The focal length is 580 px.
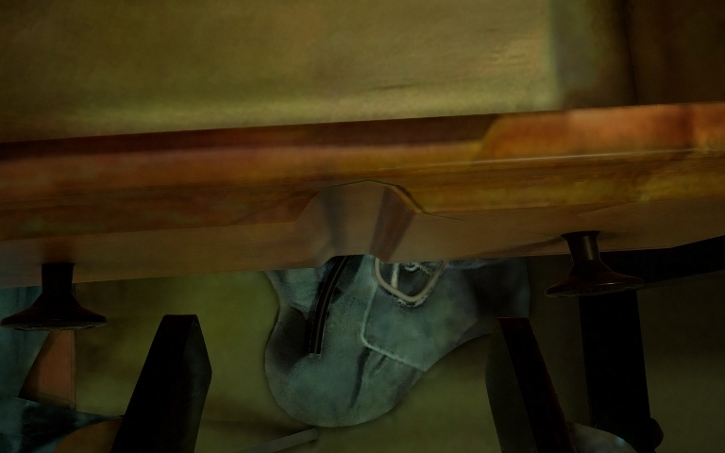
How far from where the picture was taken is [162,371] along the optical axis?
11.0 centimetres

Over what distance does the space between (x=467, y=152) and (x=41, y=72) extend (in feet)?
0.741

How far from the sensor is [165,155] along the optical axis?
0.423 feet

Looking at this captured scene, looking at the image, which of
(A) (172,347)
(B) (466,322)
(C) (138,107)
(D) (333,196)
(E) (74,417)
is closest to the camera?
(A) (172,347)

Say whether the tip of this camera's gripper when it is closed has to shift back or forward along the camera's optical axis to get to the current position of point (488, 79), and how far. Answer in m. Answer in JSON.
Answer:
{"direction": "forward", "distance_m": 0.135}

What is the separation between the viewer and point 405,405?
0.821 metres

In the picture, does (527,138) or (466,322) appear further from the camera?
(466,322)

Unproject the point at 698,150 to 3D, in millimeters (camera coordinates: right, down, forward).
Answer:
(77, -17, 132)

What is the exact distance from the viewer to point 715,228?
0.210m

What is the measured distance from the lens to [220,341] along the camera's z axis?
0.831 m

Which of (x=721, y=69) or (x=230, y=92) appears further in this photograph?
(x=230, y=92)

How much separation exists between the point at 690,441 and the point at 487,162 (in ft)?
2.880

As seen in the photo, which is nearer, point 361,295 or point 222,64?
point 222,64

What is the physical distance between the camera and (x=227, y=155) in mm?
130

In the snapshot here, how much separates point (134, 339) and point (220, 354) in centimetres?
12.5

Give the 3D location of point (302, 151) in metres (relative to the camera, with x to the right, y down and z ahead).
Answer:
(-0.014, -0.017, 0.130)

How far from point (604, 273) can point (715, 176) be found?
0.177ft

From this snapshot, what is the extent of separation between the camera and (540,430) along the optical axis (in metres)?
0.101

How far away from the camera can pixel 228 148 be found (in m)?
0.130

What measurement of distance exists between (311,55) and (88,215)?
6.18 inches

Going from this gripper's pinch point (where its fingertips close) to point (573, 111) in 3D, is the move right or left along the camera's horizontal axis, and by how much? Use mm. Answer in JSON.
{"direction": "right", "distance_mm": 52}

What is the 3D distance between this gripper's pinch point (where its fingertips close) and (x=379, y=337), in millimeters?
679

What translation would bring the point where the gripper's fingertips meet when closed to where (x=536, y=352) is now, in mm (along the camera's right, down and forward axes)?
(38, 3, -20)

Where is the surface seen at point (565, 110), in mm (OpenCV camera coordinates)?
(47, -27, 134)

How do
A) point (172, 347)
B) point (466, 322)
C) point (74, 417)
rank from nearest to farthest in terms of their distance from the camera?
1. point (172, 347)
2. point (74, 417)
3. point (466, 322)

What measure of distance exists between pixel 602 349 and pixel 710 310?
0.230m

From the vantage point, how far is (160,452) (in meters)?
0.101
